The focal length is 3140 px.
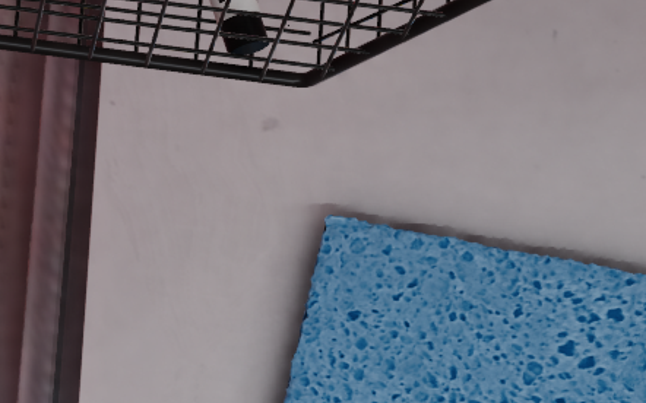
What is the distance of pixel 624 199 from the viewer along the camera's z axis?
0.950m

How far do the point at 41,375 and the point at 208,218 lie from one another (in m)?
0.070

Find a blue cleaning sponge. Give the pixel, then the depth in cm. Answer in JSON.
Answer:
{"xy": [629, 351], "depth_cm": 92.1}

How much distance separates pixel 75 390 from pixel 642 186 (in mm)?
184

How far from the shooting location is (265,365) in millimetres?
935

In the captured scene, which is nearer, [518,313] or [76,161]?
[518,313]

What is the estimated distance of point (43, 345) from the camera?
0.958m

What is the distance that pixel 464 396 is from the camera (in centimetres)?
91.6

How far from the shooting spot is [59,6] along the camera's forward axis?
0.990 meters

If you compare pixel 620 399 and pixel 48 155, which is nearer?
pixel 620 399

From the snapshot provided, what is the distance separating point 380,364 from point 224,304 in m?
0.054

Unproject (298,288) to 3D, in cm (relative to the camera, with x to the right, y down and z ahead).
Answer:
(-0.7, 2.6, 94.2)

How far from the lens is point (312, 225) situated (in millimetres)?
947

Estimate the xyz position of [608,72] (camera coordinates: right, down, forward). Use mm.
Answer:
(87, -40, 962)

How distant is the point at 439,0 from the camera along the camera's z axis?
38.13 inches

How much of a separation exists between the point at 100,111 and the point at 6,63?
0.070m

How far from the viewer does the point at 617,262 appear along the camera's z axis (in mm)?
944
